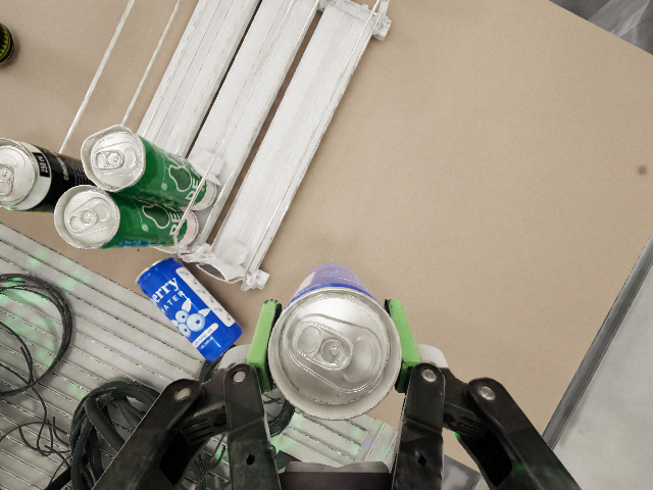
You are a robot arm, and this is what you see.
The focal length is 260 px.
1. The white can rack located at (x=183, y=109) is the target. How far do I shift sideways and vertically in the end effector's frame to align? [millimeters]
Left: 188 millimeters, then up: 83 millimeters.
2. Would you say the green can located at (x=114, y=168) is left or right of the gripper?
Left.
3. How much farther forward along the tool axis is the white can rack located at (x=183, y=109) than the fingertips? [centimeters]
26.9 centimeters.
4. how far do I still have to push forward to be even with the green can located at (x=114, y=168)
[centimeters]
10.0 centimeters.
